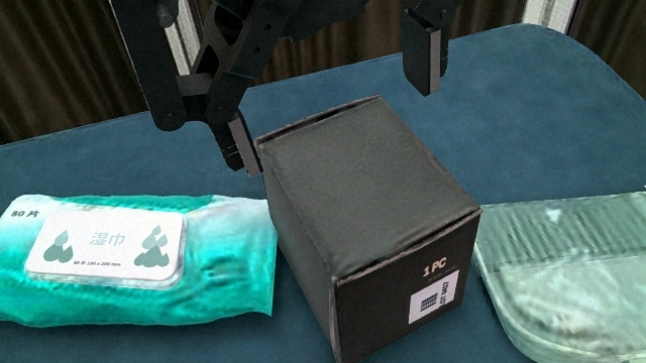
Going by depth from the camera, is the surface at (x=384, y=53) the nearer one relative to the black box near (x=375, y=208)?
(A) Yes (B) No
B
i need the depth for the surface at (x=86, y=44)
(A) 78 cm (B) 20 cm (C) 50 cm (D) 32 cm
A
need distance the black box near (x=375, y=208) to the surface at (x=587, y=345)
(A) 16 cm (B) 29 cm
A
Less than 40 cm between the lens and the surface at (x=159, y=14)?
(A) No (B) Yes
B
